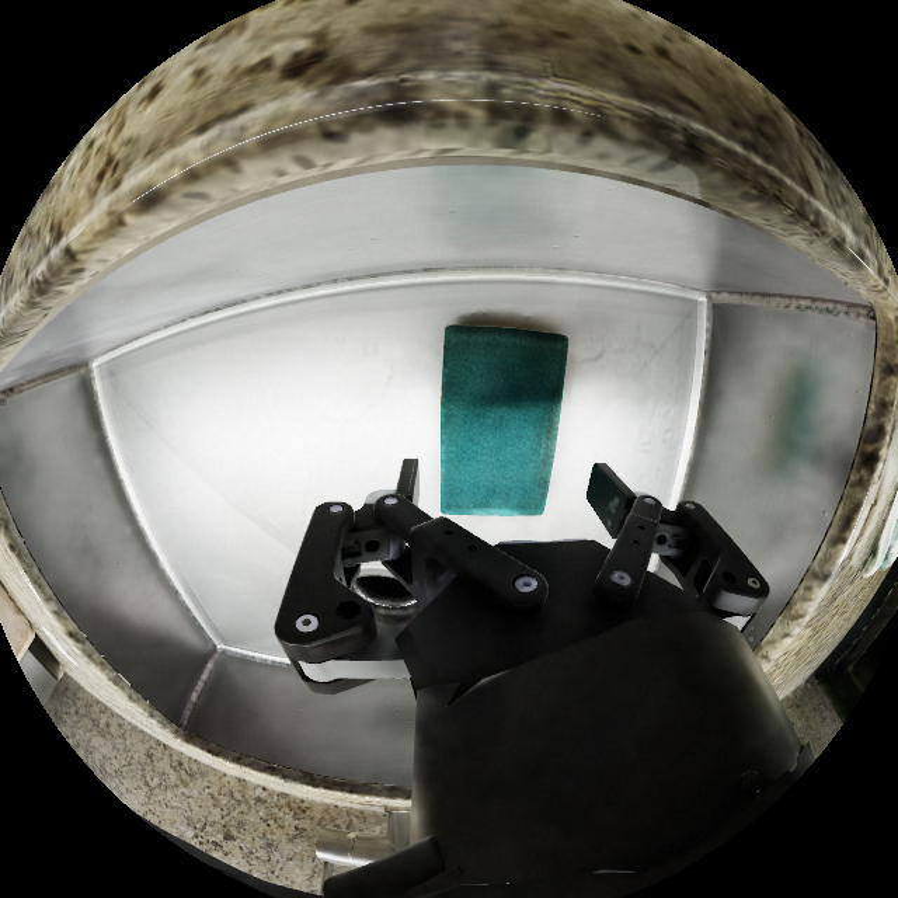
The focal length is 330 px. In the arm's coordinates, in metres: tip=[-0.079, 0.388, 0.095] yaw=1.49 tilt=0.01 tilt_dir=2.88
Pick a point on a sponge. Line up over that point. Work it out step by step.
Sponge: at (481, 437)
Going straight down, the gripper lands at: (496, 447)
Error right in the picture ≈ -0.009 m
Error up in the picture ≈ 0.006 m
Picture right, in the arm's axes = (cos(yaw), sin(yaw)) = (cos(1.49), sin(1.49)) = (0.081, 0.997)
Picture up, in the arm's axes = (-sin(yaw), cos(yaw)) = (-0.997, 0.081)
Move = error right * picture right + error up * picture up = -0.009 * (0.081, 0.997) + 0.006 * (-0.997, 0.081) = (-0.007, -0.008) m
Goal = tip + move = (-0.079, 0.388) + (-0.007, -0.008) = (-0.086, 0.380) m
Length of the move = sqrt((-0.007)^2 + (-0.008)^2) = 0.011 m
Lined up already (within 0.02 m)? 0.011 < 0.02, so yes
